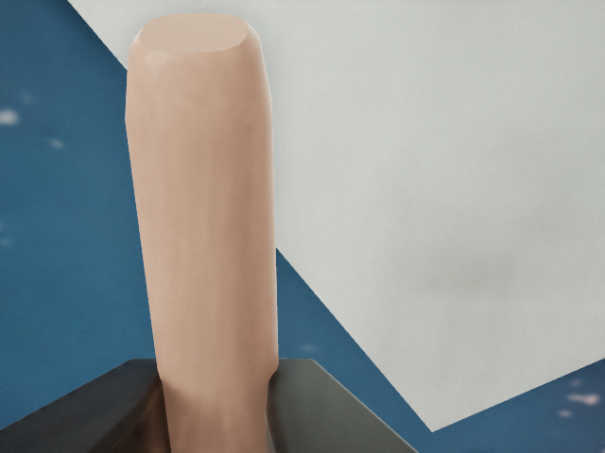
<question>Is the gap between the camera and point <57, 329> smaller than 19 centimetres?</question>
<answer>yes</answer>
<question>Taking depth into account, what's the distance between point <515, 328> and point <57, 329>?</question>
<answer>Just about 85 millimetres.</answer>
